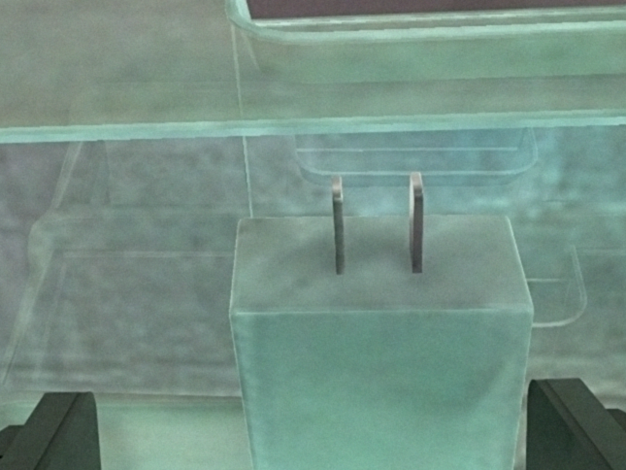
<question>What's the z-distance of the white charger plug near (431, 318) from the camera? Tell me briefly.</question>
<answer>That's 153 mm.</answer>
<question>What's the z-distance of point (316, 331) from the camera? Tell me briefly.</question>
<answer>That's 155 mm.</answer>
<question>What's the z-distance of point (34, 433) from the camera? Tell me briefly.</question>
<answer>That's 130 mm.</answer>
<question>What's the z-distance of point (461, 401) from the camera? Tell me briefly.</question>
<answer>That's 166 mm.</answer>
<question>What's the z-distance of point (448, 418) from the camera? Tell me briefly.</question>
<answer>That's 168 mm.</answer>
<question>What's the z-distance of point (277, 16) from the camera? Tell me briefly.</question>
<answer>That's 291 mm.</answer>
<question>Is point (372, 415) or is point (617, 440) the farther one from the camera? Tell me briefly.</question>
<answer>Point (372, 415) sits farther back.</answer>
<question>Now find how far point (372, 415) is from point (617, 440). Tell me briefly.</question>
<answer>Around 52 mm.</answer>
